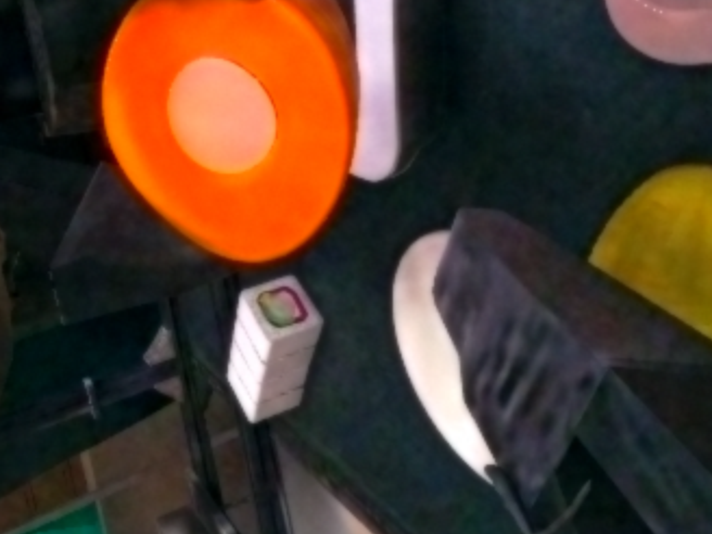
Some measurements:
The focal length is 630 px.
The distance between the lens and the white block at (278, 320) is 14 inches.
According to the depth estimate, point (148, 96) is 3 inches from the camera.
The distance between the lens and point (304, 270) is 15 inches.
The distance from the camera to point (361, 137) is 9 inches.
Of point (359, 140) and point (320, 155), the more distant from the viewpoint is point (359, 140).
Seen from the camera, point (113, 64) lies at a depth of 3 inches.
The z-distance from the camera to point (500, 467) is 3 inches.
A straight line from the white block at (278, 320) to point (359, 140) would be 6 inches long.
